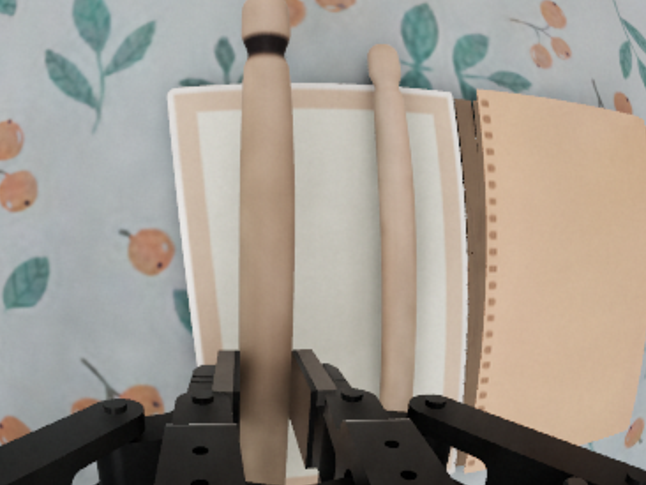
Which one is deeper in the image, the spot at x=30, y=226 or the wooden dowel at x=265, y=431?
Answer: spot at x=30, y=226
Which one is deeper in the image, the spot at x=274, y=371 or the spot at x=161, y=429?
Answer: spot at x=274, y=371
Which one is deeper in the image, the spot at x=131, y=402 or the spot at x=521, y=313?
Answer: spot at x=521, y=313
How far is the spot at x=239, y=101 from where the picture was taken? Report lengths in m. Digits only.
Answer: 0.190
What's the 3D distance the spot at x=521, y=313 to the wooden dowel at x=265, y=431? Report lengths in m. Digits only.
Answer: 0.160
